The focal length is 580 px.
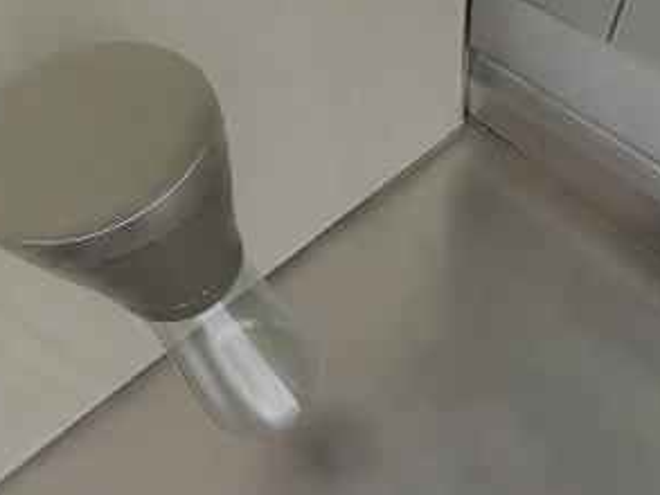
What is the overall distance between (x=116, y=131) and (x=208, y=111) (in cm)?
2.1

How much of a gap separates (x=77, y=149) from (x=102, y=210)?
2.0 centimetres

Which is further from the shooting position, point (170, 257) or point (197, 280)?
point (197, 280)

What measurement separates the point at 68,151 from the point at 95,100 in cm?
1.6

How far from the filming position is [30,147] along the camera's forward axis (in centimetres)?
13.9

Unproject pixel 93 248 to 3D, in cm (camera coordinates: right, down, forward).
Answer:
(-5.0, 0.0, 12.8)

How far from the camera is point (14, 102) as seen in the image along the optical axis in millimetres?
148

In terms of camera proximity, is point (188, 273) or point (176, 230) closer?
point (176, 230)

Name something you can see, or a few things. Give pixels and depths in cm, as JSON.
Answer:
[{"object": "silver lid", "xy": [122, 163], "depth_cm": 13.3}, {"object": "glass shaker", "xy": [266, 347], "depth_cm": 22.4}]

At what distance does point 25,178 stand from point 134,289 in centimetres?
3.6

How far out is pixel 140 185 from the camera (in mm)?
129

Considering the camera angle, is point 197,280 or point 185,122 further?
point 197,280

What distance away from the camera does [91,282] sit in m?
0.145

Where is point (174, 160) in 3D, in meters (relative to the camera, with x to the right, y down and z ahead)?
(-0.034, -0.019, 0.132)

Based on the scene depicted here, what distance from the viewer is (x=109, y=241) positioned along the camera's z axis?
0.127 m

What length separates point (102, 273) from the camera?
13.9 centimetres

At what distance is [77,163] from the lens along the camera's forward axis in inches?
5.30

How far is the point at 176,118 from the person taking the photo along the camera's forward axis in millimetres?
138
